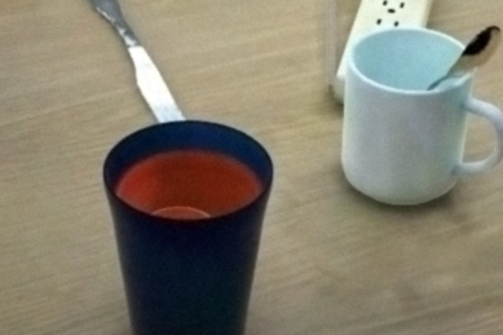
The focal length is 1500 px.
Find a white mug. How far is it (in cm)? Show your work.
Location: (415, 158)
Opposite edges: (425, 28), (425, 201)
Size in pixels = 201 - 28 = 173 px
Physical size ≈ 11.0 cm
Distance = focal length × physical size / size in pixels = 1500 × 11.0 / 173 = 95.4 cm
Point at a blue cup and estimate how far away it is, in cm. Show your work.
Location: (159, 268)
Opposite edges: (117, 250), (258, 250)
Size in pixels = 258 - 117 = 141 px
Physical size ≈ 7.1 cm
Distance = focal length × physical size / size in pixels = 1500 × 7.1 / 141 = 75.5 cm
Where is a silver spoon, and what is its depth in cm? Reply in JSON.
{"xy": [463, 65], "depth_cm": 84.7}
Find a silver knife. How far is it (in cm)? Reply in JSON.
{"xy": [158, 91], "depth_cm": 102.0}
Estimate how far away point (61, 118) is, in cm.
98.9
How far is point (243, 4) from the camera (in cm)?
113.2
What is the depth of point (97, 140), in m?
0.971
